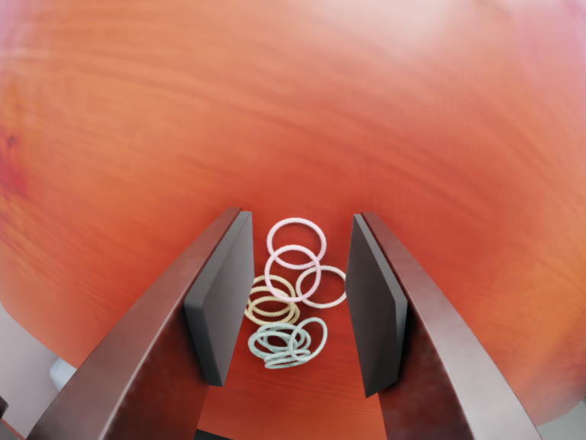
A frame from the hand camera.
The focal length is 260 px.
Prompt: How far back from the lens is the light blue hair tie @ (294, 357)?
Response: roughly 10 cm

Prompt: Of the point at (302, 265) and the point at (426, 74), which sits deeper in the scene?
Response: the point at (302, 265)

Prompt: The point at (333, 51) or the point at (427, 258), which one's closer?
Response: the point at (333, 51)

Prompt: What's the straight distance from the pink hair tie @ (286, 247) over to the point at (302, 265)?
Response: roughly 1 cm

Prompt: Compute the depth of the pink hair tie @ (286, 247) in camera coordinates.
Response: roughly 9 cm

Prompt: what is distance of the point at (483, 228) to the camera
Response: roughly 9 cm

